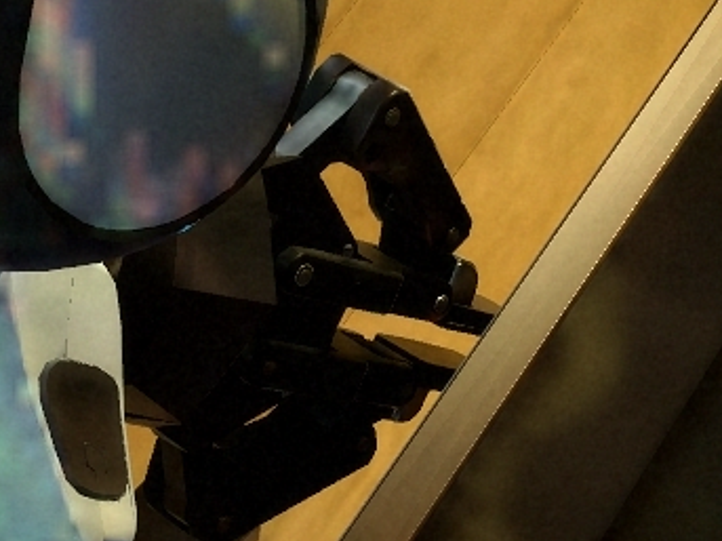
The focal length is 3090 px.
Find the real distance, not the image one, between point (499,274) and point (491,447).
127.9 cm
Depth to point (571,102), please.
215.0 cm
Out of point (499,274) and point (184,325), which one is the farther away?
Point (499,274)
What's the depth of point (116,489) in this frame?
67.5 cm
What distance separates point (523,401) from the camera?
78.1 cm
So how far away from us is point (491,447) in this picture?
77.1 cm
